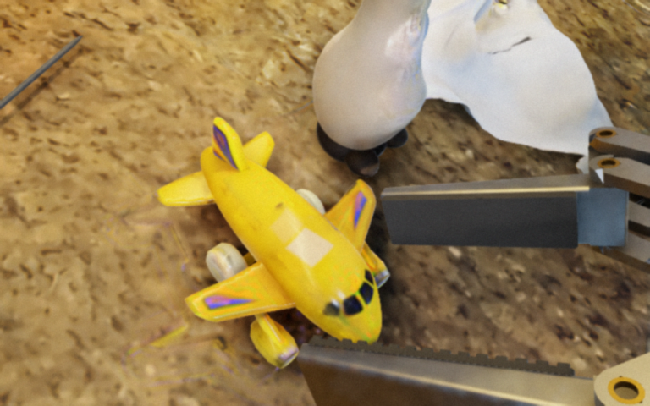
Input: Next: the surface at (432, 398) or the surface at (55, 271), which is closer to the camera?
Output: The surface at (432, 398)
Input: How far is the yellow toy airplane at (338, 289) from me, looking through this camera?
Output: 22.5 centimetres
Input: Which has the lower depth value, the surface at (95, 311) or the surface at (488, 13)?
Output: The surface at (95, 311)
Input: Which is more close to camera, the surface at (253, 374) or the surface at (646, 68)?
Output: The surface at (253, 374)
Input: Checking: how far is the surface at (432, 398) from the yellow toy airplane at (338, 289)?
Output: 11.0 centimetres
